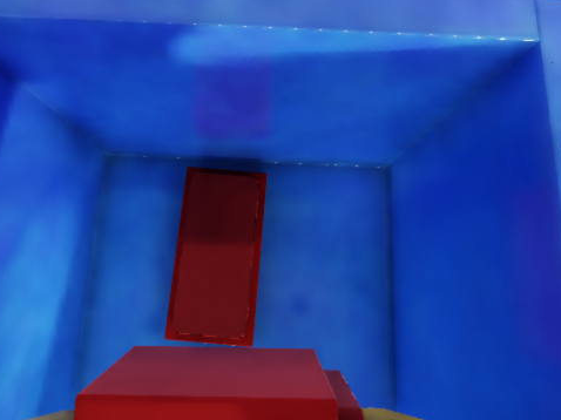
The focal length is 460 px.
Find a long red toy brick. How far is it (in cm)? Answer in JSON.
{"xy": [227, 211], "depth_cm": 17.3}
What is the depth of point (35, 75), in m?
0.126
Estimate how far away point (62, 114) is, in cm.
15.6
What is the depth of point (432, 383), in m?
0.144
